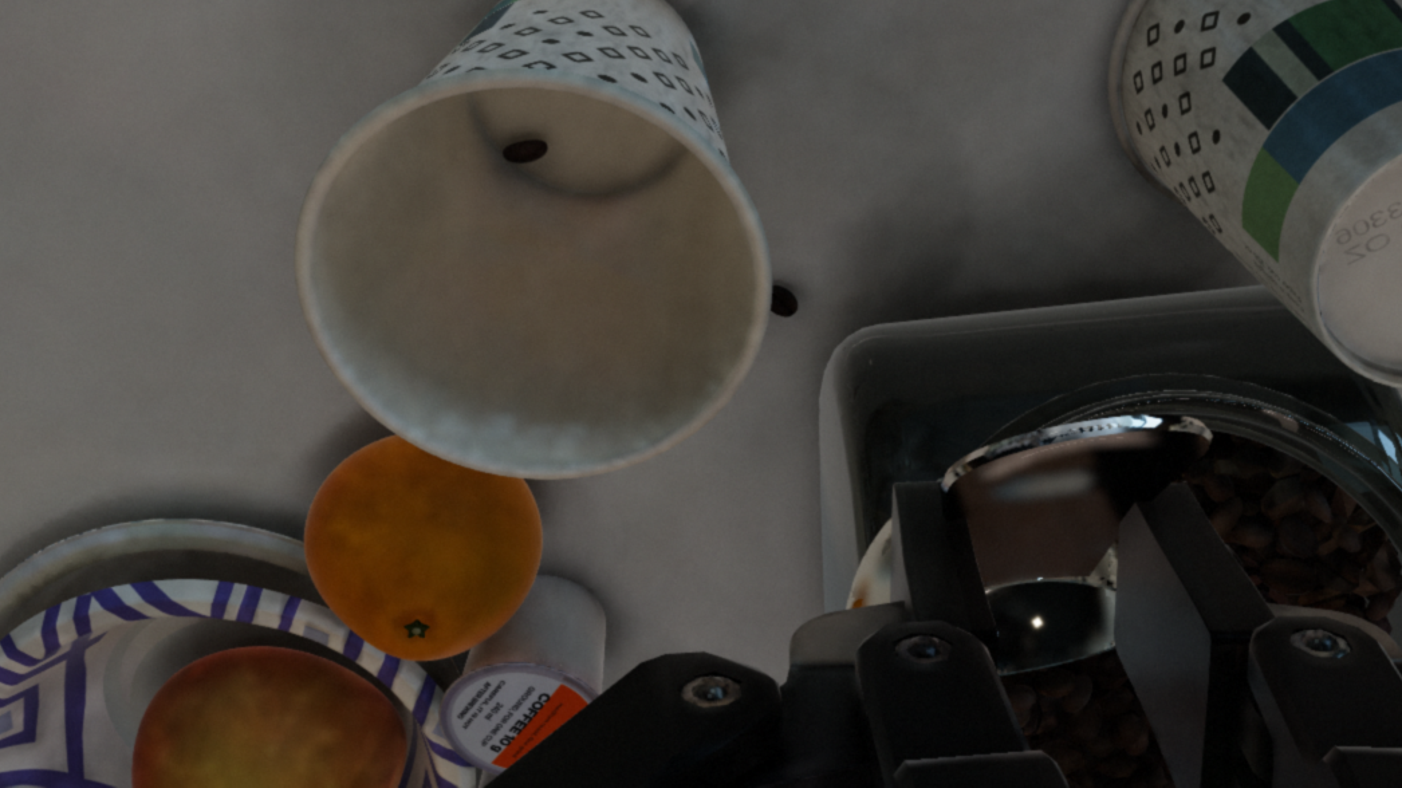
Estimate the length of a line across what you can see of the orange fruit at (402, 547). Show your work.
Actual size ≈ 6.4 cm
Edge pixels: (307, 515), (529, 592)
Size in the image = √((529 − 307)² + (592 − 515)²) = 235 px
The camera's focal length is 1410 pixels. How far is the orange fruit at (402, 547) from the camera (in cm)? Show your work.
Distance = focal length × actual size / size in the image = 1410 × 6.4 / 235 = 38.4 cm
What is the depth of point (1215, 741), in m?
0.13
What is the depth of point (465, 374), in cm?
30.4
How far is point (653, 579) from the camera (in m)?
0.45
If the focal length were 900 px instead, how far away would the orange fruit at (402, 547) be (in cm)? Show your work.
Distance = focal length × actual size / size in the image = 900 × 6.4 / 235 = 24.5 cm
